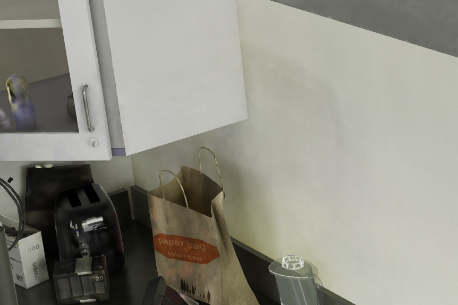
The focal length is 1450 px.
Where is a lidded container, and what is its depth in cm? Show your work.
Location: (277, 268)
Endpoints: (268, 267), (316, 267)
Apparent size = 316 - 268 = 48 px
True size ≈ 11.3 cm
Distance from the camera = focal length * true size / apparent size = 1450 * 11.3 / 48 = 341.4 cm
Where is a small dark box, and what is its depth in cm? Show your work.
Location: (83, 279)
Endpoints: (53, 283), (108, 277)
Apparent size = sqrt((108 - 53)^2 + (283 - 277)^2) = 55 px
True size ≈ 14.0 cm
Distance from the camera = focal length * true size / apparent size = 1450 * 14.0 / 55 = 369.1 cm
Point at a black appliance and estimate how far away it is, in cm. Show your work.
Location: (100, 228)
Endpoints: (56, 236), (119, 225)
Apparent size = sqrt((119 - 56)^2 + (236 - 225)^2) = 64 px
True size ≈ 17.4 cm
Distance from the camera = focal length * true size / apparent size = 1450 * 17.4 / 64 = 394.2 cm
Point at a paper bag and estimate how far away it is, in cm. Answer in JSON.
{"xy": [177, 210], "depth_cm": 341.3}
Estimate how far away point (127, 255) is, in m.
3.899
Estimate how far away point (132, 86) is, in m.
3.236
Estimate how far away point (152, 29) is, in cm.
322.0
